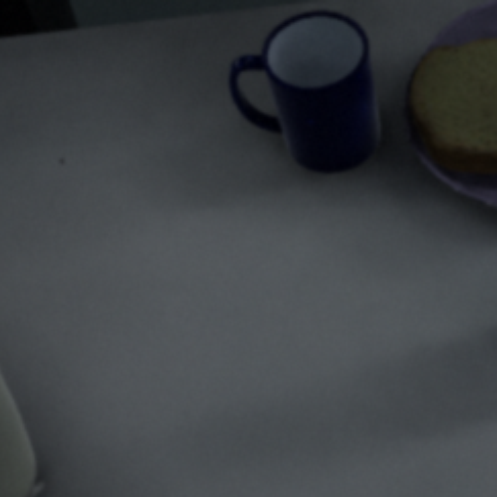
Input: What's the blue mug at (309, 84)'s width?
Output: around 0.10 m
